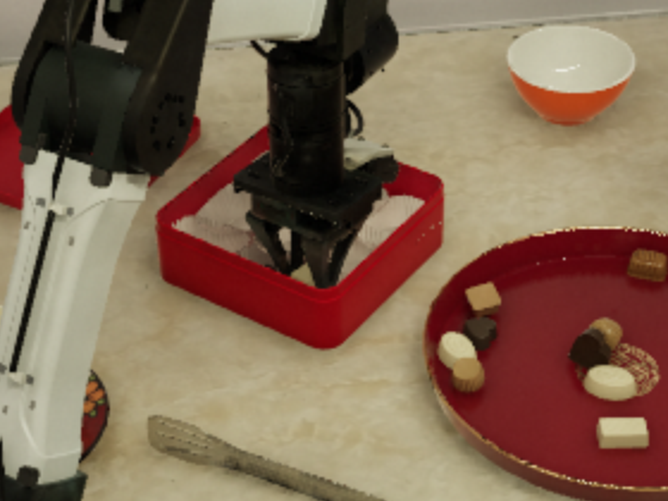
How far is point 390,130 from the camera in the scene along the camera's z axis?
1.527 m

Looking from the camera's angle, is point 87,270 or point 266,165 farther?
point 266,165

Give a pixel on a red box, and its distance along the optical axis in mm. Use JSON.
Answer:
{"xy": [180, 249], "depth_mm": 1314}

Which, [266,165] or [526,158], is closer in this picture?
[266,165]

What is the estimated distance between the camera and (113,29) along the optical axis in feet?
3.231

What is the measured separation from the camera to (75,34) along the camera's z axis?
0.941 m

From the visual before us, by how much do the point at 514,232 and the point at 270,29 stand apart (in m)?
0.405

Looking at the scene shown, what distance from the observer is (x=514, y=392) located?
123.6 cm

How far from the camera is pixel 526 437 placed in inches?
47.14

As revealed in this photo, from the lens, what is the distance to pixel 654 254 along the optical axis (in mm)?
1339

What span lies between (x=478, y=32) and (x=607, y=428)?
1.958 ft

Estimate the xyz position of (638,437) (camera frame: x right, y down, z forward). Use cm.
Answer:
(22.1, 13.6, 118.3)

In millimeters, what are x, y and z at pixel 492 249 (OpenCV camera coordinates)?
(130, -1, 1333)

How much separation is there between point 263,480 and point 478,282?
27.2 centimetres

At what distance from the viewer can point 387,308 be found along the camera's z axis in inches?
52.04

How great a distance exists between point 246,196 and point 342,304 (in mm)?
196

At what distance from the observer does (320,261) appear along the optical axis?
4.060ft
